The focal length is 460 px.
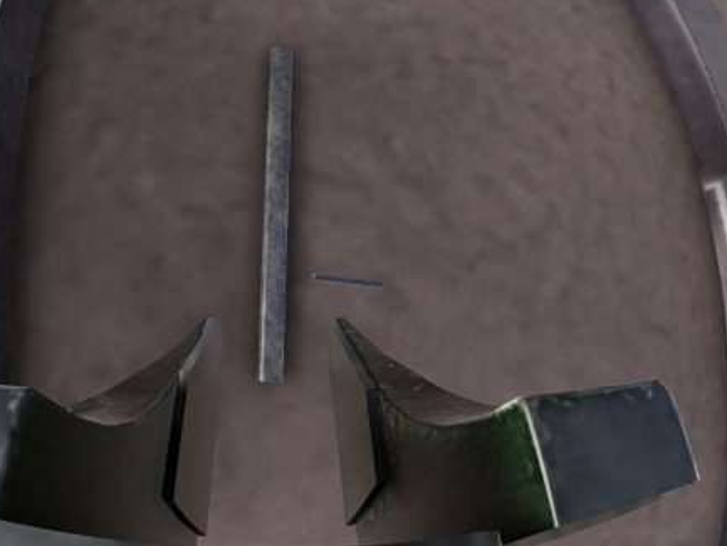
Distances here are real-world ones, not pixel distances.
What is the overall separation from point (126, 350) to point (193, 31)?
15.8 centimetres

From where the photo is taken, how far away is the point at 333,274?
7.64 inches

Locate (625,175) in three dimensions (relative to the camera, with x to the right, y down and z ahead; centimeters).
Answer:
(15.8, -5.6, 24.2)

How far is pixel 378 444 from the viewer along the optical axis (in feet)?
0.280

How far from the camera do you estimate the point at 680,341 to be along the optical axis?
23.6cm

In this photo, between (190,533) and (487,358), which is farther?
(487,358)

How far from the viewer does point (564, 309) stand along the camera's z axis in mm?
218

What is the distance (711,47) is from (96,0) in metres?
0.393

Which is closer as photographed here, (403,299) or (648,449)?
(648,449)

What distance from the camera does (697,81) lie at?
24.1 cm

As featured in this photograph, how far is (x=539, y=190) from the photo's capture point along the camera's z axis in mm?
224

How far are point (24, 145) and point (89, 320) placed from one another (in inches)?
3.71

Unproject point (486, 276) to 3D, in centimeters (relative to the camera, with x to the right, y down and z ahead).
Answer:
(5.7, 0.1, 21.0)

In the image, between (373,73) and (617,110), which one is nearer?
(373,73)

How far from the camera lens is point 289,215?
0.636ft

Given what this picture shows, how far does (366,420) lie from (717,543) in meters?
0.345

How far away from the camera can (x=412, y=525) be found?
68 mm

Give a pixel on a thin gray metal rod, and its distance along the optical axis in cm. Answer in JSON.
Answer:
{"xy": [279, 83], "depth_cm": 19.4}
